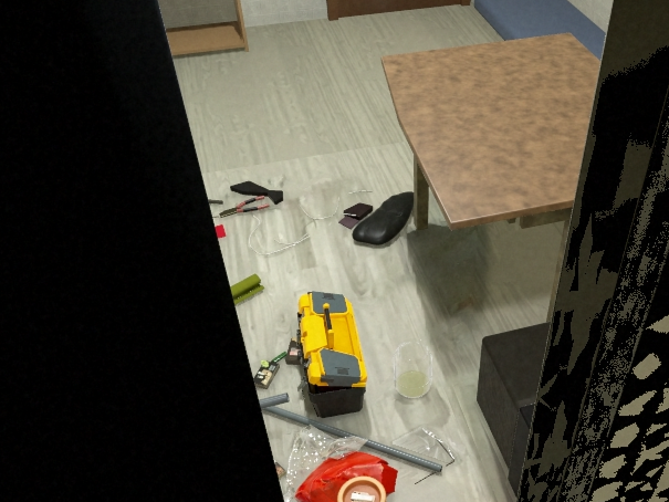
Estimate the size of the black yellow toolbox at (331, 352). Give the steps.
Real size ~ 39.4 cm
Edge pixels: (330, 293), (333, 416)
Size in the image = sqrt((333 - 330)**2 + (416 - 293)**2) = 123 px
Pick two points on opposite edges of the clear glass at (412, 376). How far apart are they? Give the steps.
Real size ~ 19.0 cm
Edge pixels: (412, 338), (412, 398)
Size in the image = 398 - 338 = 60 px
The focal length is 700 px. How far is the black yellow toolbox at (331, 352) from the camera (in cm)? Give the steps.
Depth = focal length * real size / size in the image = 700 * 39.4 / 123 = 224.2 cm
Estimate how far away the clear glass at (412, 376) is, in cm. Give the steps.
Depth = focal length * real size / size in the image = 700 * 19.0 / 60 = 221.7 cm
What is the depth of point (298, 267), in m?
2.675
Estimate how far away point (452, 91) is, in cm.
220.3
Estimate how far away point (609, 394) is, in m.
1.257
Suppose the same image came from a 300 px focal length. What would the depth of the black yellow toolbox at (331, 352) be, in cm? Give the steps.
Depth = focal length * real size / size in the image = 300 * 39.4 / 123 = 96.1 cm
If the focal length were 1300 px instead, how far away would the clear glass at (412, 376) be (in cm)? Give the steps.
Depth = focal length * real size / size in the image = 1300 * 19.0 / 60 = 411.7 cm
